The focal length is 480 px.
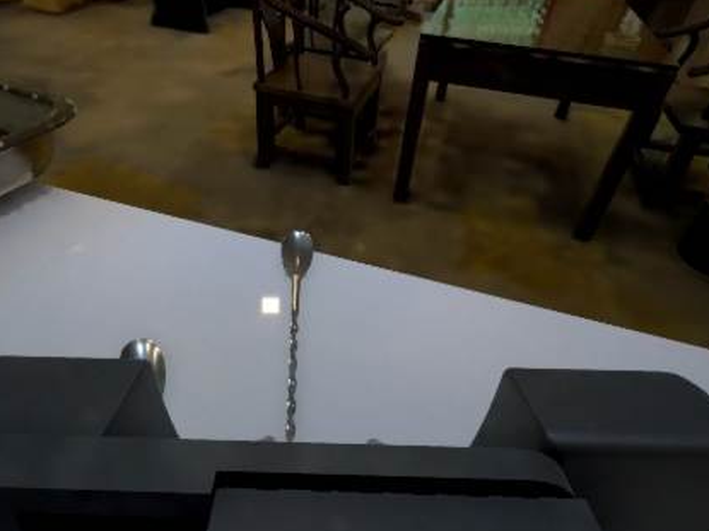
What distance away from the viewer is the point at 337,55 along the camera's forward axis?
6.210ft

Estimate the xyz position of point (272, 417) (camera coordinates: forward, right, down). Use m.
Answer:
(0.202, -0.035, 0.065)

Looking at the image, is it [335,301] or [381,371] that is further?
[335,301]

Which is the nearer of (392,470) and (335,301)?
(392,470)

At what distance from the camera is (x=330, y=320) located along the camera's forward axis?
0.249m

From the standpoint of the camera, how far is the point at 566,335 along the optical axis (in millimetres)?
258

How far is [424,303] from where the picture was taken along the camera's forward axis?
266 millimetres

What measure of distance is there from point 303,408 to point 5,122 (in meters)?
0.334

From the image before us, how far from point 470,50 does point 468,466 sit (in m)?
1.961

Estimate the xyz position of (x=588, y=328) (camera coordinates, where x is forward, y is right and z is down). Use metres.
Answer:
(0.264, 0.122, 0.033)

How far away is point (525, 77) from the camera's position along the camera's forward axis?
1792 mm

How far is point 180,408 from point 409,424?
98 mm

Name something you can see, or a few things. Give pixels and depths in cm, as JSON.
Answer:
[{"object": "table", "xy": [569, 58], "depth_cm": 175.2}, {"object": "horseshoe chair", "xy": [339, 70], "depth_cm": 194.7}, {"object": "silver bar spoon", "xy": [301, 260], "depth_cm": 28.2}]

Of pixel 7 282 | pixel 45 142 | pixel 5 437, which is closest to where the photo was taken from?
pixel 5 437

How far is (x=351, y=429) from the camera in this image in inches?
7.96

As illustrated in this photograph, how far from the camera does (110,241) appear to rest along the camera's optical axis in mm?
279

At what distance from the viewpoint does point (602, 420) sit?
4.6 centimetres

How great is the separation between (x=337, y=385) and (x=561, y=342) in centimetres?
11.9
